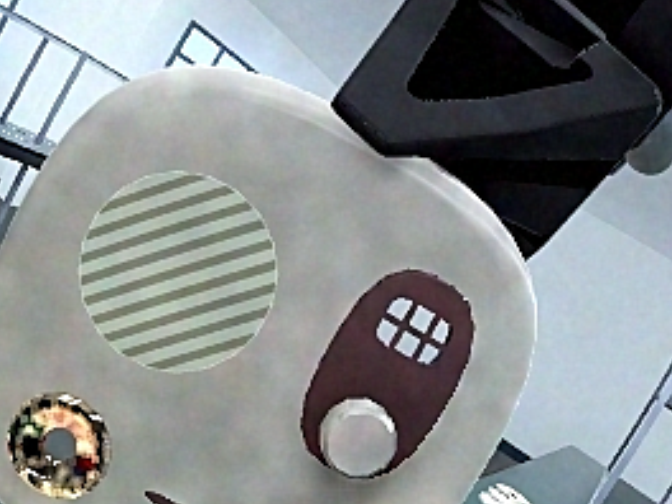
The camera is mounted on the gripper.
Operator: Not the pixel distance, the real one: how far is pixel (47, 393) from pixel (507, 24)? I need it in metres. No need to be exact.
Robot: About 0.13 m
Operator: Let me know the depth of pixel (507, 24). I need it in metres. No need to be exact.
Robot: About 0.17 m
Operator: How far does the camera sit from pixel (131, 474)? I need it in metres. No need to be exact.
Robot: About 0.13 m
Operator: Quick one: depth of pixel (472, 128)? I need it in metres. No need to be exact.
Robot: About 0.14 m
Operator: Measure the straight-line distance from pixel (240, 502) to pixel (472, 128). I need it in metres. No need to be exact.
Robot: About 0.08 m
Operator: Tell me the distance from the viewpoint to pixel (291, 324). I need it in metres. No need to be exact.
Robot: About 0.13 m
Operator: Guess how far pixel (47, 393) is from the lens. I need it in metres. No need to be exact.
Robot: About 0.13 m
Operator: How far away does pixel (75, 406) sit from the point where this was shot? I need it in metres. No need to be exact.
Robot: About 0.13 m
